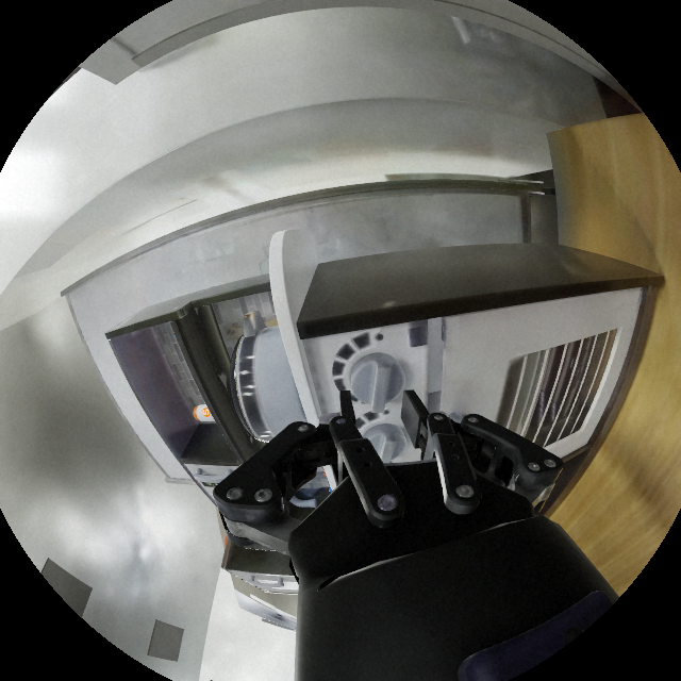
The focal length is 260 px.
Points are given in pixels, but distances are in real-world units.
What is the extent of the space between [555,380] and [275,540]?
31.2cm

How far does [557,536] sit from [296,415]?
8.25 inches

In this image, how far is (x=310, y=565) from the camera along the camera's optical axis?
4.8 cm

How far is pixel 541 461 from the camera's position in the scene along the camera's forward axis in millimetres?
76

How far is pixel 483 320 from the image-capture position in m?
0.181

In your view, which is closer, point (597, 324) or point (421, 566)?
point (421, 566)

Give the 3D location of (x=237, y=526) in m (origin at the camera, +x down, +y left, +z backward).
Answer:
(0.060, 0.033, -0.066)

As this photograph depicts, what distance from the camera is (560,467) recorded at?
6.9cm

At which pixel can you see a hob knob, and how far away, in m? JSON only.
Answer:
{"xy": [386, 372], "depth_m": 0.170}

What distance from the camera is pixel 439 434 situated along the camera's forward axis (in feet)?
0.323

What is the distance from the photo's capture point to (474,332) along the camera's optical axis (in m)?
0.186

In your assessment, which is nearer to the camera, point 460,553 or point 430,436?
point 460,553

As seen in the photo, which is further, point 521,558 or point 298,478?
point 298,478

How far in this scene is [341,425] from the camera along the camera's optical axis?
11.5 centimetres

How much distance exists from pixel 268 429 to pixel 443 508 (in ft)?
0.616

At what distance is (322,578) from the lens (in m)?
0.044

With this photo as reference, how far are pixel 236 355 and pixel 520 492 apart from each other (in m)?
0.231

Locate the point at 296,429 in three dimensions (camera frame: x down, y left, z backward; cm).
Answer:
(4.0, 2.0, -11.1)
